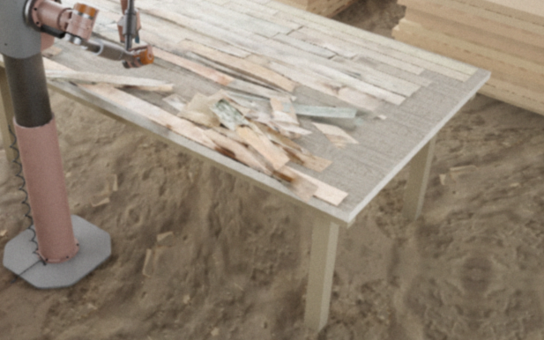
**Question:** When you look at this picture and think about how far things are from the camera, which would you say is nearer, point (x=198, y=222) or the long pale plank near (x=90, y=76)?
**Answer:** That's the long pale plank near (x=90, y=76).

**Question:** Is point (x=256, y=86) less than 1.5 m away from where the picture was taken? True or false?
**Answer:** false

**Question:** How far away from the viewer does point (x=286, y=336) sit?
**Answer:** 3.38 m, roughly.

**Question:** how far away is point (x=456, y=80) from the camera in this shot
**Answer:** I'd estimate 3.53 m.

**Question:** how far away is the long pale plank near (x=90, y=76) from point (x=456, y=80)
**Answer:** Best guess: 1.70 m.

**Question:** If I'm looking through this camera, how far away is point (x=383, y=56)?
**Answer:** Approximately 3.68 m.

